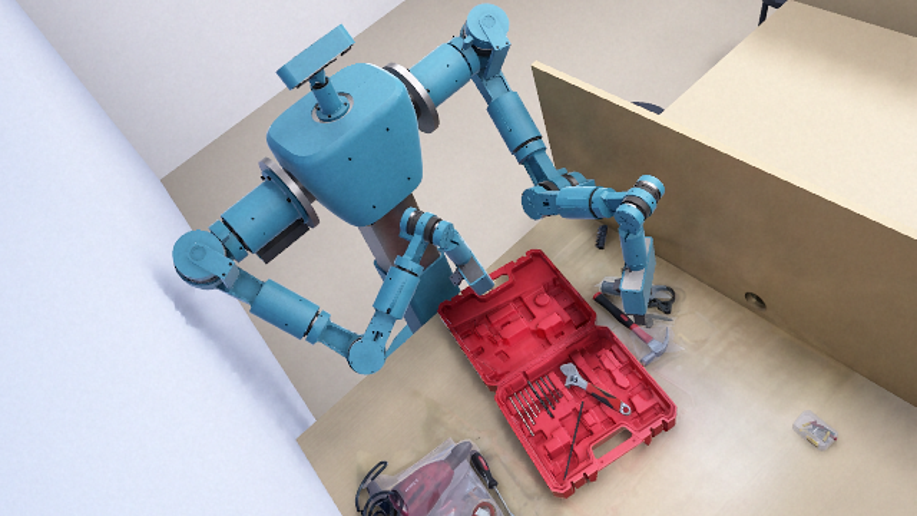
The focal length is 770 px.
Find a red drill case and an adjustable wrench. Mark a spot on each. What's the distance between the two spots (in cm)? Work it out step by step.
Red drill case: pixel (499, 321), depth ~ 181.8 cm
Adjustable wrench: pixel (596, 392), depth ~ 164.4 cm
Difference in the image plane ~ 24.1 cm
Depth difference = 181.8 - 164.4 = 17.4 cm
Straight-line distance = sqrt(difference in the image plane**2 + depth difference**2) = sqrt(24.1**2 + 17.4**2) = 29.7 cm
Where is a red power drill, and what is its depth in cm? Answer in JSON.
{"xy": [414, 492], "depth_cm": 157.6}
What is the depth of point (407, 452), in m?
1.712
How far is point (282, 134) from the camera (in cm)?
154.6
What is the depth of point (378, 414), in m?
1.791
